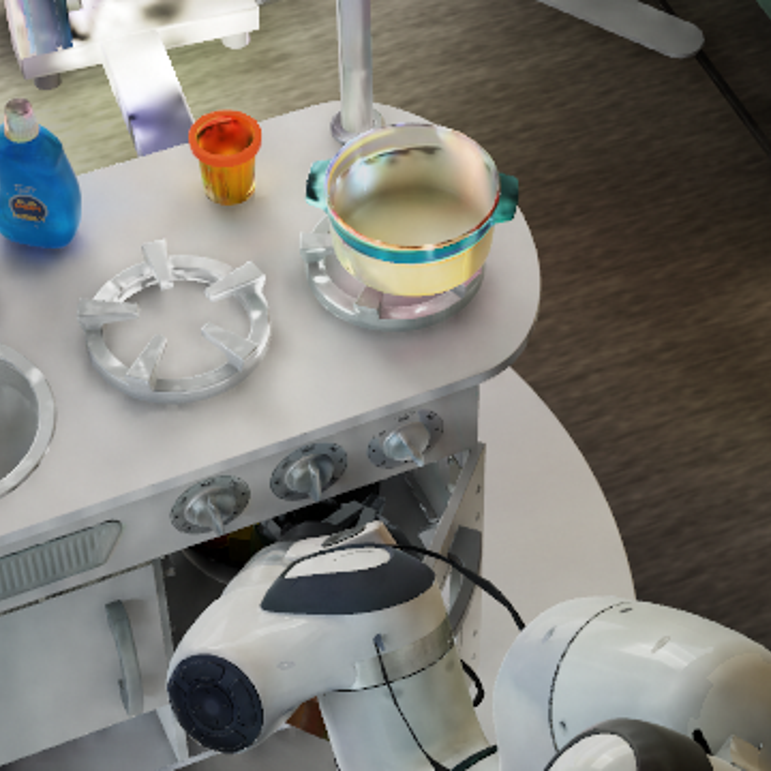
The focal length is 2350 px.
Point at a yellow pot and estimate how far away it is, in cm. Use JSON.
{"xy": [435, 198], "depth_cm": 174.3}
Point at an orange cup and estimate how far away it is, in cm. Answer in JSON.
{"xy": [228, 133], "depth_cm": 177.4}
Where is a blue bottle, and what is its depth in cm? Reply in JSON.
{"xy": [24, 210], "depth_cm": 171.0}
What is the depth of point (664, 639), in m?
1.240
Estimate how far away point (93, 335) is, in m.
1.673
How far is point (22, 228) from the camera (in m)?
1.726
